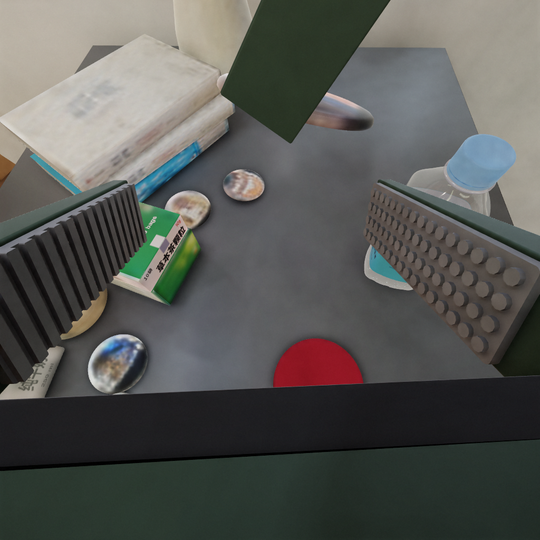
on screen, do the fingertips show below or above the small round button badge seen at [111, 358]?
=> Above
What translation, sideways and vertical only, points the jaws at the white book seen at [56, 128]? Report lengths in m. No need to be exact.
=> 0.23 left, 0.02 up
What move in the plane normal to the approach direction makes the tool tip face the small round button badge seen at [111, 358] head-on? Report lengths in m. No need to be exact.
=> 0.15 left, 0.18 down
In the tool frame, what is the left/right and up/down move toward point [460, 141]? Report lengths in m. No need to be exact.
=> 0.31 right, 0.00 up
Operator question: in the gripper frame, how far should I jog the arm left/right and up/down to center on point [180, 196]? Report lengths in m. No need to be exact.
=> 0.10 left, 0.06 down
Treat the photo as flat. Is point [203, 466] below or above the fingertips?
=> Below
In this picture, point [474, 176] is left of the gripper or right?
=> right
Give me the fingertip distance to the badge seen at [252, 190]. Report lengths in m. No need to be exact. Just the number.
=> 0.26
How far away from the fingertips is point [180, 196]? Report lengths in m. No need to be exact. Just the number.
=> 0.28
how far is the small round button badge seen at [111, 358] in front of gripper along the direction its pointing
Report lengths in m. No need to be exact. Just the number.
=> 0.09
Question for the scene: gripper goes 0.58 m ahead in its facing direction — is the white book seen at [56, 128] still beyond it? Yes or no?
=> No
